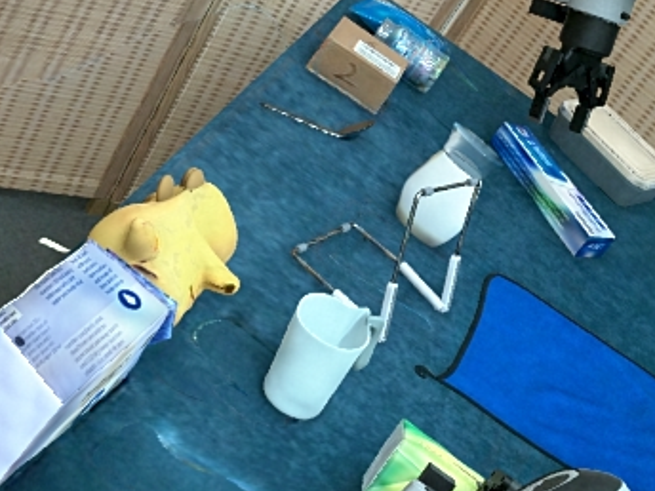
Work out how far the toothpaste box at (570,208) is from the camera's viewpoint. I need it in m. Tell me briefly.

2.15 m, roughly.

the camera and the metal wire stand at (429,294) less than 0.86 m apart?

no

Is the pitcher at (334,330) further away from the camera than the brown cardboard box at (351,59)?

no

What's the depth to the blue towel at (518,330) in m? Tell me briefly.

1.91 m or so.

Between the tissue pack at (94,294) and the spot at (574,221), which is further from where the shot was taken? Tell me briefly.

The spot at (574,221) is deeper.

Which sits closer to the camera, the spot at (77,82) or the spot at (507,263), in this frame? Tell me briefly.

The spot at (507,263) sits closer.

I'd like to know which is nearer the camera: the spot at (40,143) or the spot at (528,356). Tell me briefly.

The spot at (528,356) sits closer.

